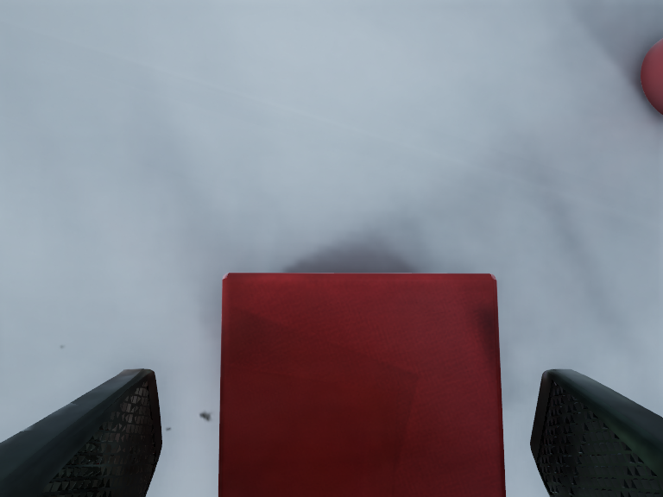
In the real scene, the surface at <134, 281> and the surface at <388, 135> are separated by nine centimetres, point to point.
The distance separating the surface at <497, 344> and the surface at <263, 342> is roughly four centimetres.
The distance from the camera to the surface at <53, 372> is twelve centimetres.
